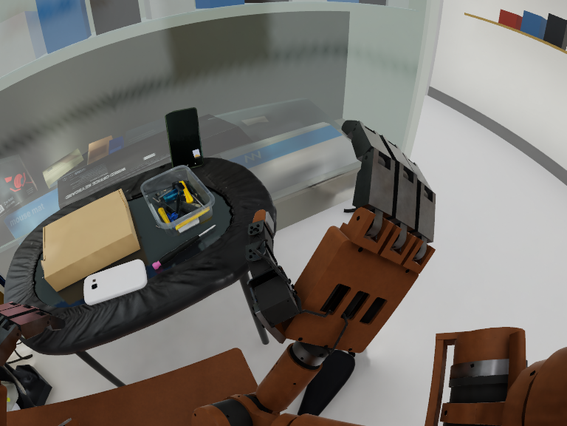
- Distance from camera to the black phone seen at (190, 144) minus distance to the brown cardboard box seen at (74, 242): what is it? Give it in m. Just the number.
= 0.215
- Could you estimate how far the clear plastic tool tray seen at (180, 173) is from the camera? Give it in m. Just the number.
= 0.637
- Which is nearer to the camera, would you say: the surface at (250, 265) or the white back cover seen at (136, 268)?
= surface at (250, 265)
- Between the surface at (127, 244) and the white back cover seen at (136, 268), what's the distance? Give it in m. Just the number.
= 0.053
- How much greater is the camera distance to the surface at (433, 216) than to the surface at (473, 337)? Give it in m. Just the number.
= 0.106
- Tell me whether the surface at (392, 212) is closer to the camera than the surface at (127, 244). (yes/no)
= Yes.
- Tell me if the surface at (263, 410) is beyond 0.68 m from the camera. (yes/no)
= No.
